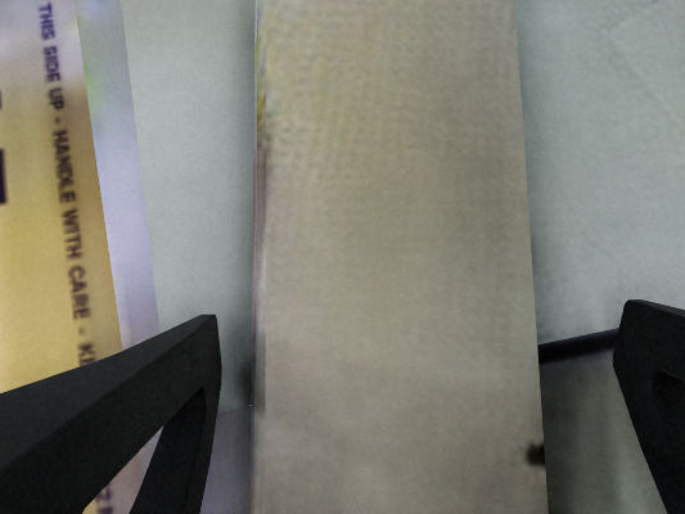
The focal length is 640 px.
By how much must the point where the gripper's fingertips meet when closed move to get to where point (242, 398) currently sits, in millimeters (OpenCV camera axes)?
(-34, 13, 6)

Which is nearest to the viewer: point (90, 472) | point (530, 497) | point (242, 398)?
point (90, 472)

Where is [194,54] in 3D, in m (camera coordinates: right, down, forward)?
(-0.033, -0.046, 0.144)

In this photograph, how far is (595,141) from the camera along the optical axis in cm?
13.9

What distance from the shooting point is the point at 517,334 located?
0.111m

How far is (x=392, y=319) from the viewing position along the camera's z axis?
110 mm

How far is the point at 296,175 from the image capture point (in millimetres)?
116

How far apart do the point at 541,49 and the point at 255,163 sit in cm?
7.1

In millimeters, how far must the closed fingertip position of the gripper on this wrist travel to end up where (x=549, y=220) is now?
40

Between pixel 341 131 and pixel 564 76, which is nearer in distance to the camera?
pixel 341 131

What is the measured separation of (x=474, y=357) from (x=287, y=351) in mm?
32

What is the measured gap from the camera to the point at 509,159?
4.74 inches

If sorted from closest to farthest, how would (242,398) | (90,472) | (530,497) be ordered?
(90,472) → (530,497) → (242,398)

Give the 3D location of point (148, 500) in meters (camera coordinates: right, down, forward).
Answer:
(-0.029, 0.037, 0.096)

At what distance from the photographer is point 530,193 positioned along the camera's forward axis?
136 millimetres

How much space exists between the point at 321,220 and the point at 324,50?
3.5cm

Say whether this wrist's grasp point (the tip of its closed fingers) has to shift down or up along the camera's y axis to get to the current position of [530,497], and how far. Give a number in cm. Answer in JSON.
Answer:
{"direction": "down", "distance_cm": 2.4}

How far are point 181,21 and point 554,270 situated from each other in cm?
10.0

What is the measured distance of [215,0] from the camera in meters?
0.148

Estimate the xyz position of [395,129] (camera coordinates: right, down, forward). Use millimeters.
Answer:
(10, -24, 120)

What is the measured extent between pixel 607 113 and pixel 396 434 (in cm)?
8.6

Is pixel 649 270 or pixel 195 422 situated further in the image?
pixel 649 270

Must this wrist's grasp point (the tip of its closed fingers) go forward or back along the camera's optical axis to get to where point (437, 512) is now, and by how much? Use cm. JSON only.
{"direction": "back", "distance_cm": 1.8}

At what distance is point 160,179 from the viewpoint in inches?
5.38

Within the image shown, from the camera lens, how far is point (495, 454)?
0.105 metres

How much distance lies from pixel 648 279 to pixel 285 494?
0.085 metres

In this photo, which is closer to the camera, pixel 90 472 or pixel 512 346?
pixel 90 472
